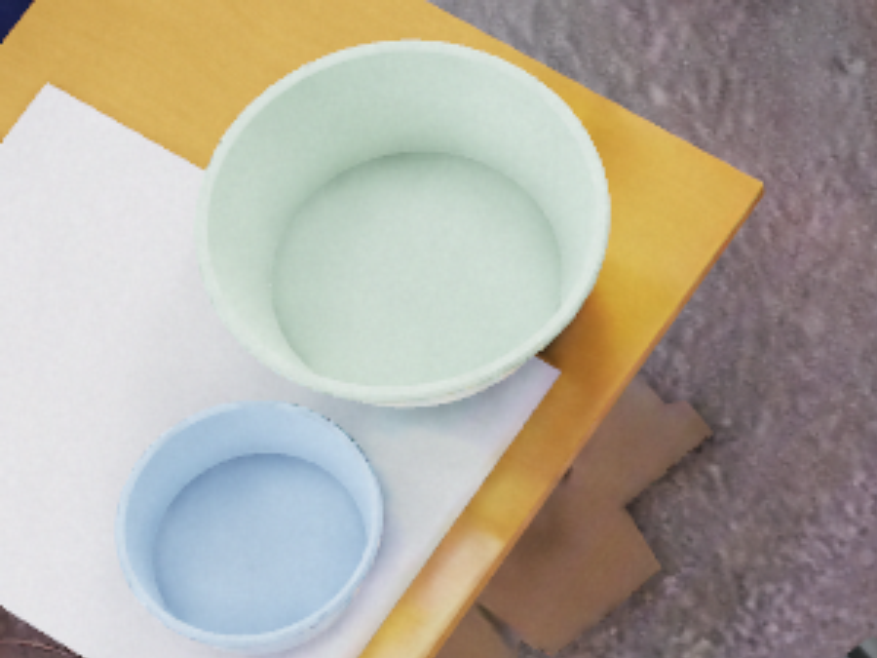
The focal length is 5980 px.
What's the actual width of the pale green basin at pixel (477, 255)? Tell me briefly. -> Around 0.32 metres, I'd say.
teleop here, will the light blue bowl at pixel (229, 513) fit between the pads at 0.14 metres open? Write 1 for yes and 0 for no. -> 0
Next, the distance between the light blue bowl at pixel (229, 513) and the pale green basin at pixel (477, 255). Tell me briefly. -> My estimate is 0.29 metres.
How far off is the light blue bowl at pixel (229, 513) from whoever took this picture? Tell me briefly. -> The depth is 4.61 metres.
